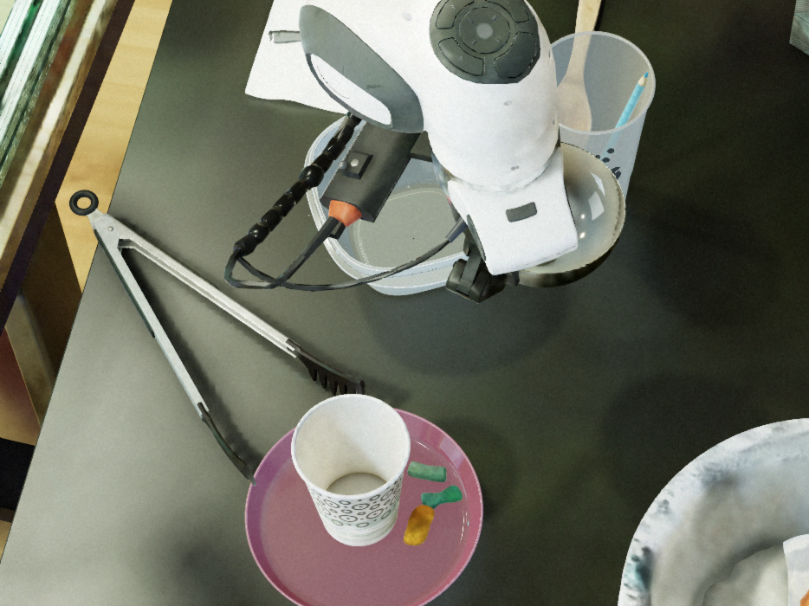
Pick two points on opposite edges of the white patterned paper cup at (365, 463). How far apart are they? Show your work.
Real size ~ 8.5 cm
Endpoints: (309, 491), (410, 441)
Apparent size = sqrt((410 - 309)**2 + (491 - 441)**2) = 113 px
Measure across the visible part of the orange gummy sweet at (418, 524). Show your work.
Real size ~ 3.5 cm
Endpoints: (411, 545), (425, 505)
Apparent size = sqrt((425 - 411)**2 + (545 - 505)**2) = 42 px
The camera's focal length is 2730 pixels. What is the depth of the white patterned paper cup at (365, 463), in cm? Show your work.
Distance from the camera = focal length * real size / apparent size = 2730 * 8.5 / 113 = 205.4 cm
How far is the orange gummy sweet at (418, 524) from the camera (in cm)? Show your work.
Distance from the camera = focal length * real size / apparent size = 2730 * 3.5 / 42 = 227.5 cm
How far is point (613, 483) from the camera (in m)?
2.16
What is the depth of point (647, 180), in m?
2.30
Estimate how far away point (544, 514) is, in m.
2.14
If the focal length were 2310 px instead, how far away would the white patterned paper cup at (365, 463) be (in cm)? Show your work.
Distance from the camera = focal length * real size / apparent size = 2310 * 8.5 / 113 = 173.8 cm
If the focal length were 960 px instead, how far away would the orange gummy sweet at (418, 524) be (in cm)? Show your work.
Distance from the camera = focal length * real size / apparent size = 960 * 3.5 / 42 = 80.0 cm
